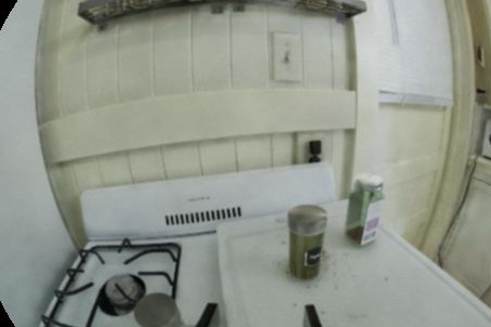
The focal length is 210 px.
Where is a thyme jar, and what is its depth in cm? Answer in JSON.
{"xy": [310, 246], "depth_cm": 20.8}
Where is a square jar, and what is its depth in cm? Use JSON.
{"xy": [362, 201], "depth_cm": 25.5}
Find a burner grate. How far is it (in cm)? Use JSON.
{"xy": [88, 251], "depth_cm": 26.5}
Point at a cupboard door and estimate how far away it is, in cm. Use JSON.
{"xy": [479, 248], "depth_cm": 77.0}
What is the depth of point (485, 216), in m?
0.76
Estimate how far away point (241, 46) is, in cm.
39.0
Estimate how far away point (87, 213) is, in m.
0.33
